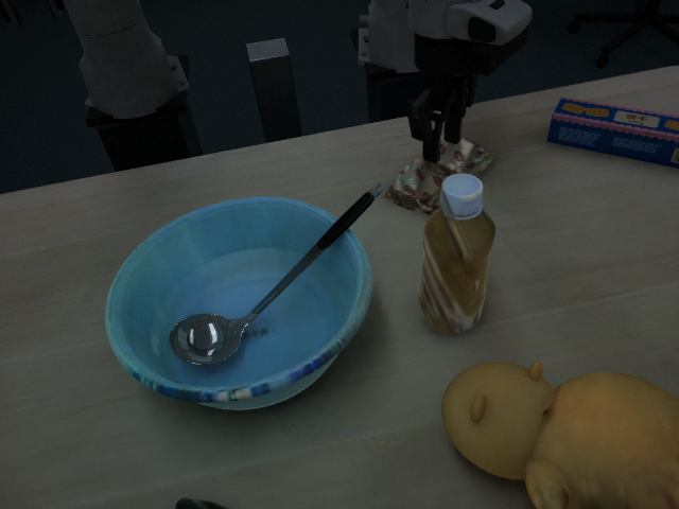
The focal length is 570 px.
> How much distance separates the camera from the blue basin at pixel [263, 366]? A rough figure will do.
22 inches
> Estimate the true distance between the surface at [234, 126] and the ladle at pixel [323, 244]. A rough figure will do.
75 inches
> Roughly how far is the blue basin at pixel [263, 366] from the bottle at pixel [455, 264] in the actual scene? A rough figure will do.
8 inches
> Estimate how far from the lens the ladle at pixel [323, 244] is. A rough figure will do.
23 inches
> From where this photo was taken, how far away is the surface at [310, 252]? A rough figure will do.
24 inches
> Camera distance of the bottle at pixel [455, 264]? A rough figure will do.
21 inches
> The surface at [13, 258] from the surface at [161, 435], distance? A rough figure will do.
15 inches
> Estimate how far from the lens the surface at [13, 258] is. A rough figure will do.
30 inches
